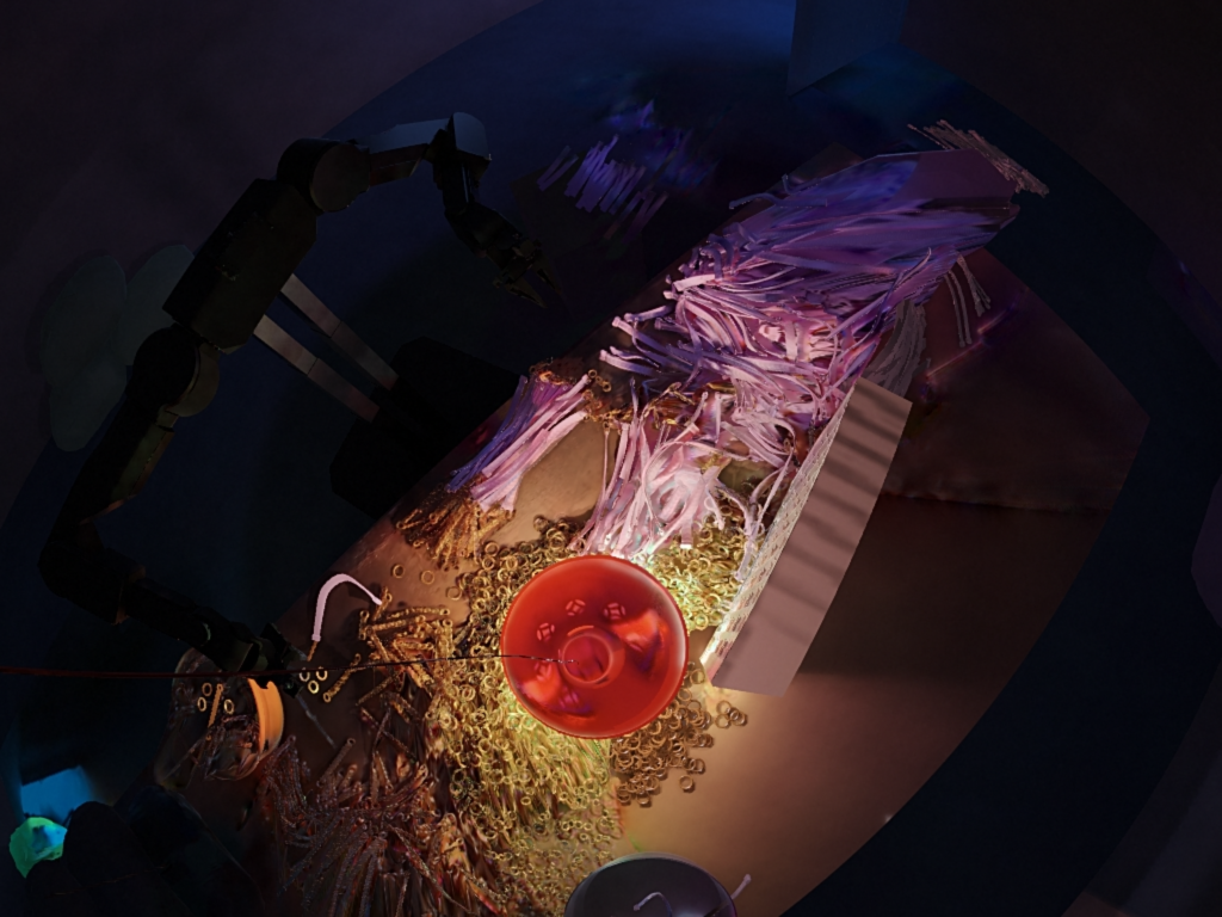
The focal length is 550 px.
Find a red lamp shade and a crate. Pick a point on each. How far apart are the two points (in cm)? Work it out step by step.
Red lamp shade: at (578, 623), depth ≈ 69.6 cm
Crate: at (807, 535), depth ≈ 52.8 cm
Difference across the image ≈ 27.9 cm
Depth difference = 69.6 - 52.8 = 16.8 cm
Total distance = sqrt(difference across the image^2 + depth difference^2) = sqrt(27.9^2 + 16.8^2) = 32.6 cm
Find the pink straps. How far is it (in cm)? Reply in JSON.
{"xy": [684, 491], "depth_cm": 99.2}
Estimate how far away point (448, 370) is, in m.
1.70
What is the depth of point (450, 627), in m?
0.99
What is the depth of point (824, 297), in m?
0.91
